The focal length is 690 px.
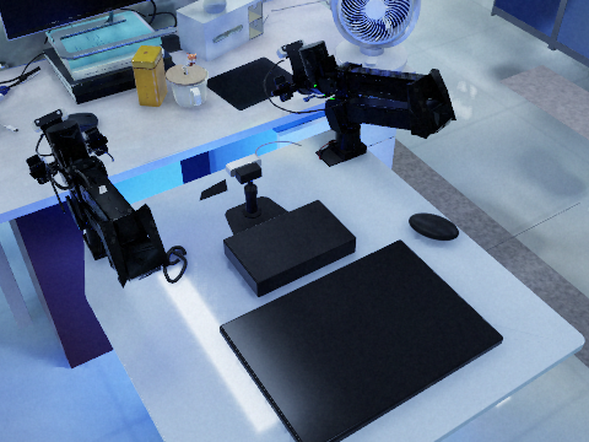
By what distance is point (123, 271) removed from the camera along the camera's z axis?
113.7 cm

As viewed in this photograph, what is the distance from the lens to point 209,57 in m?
1.951

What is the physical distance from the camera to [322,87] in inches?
61.40

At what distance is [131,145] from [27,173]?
0.794 ft

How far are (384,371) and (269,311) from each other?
0.790ft

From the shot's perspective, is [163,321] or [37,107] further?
[37,107]

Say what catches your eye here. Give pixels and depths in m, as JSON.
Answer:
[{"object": "black box", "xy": [282, 255], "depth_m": 1.341}, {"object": "monitor", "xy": [14, 23], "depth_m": 1.676}, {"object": "turquoise book", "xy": [128, 30], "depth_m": 1.899}, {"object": "black mouse", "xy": [439, 226], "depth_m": 1.412}]

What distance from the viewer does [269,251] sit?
4.432ft

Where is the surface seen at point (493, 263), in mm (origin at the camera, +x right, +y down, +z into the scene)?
(404, 86, 1385)

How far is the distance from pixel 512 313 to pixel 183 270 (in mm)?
637

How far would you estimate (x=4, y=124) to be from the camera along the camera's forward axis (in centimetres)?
173.1

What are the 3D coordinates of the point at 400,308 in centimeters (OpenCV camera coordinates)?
(19.7, 16.3, 127.3)

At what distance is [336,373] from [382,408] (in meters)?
0.098

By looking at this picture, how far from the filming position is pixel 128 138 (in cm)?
169.2

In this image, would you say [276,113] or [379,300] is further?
[276,113]

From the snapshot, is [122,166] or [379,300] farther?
[122,166]

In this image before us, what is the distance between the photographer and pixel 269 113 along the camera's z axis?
69.76 inches

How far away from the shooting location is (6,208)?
4.940ft
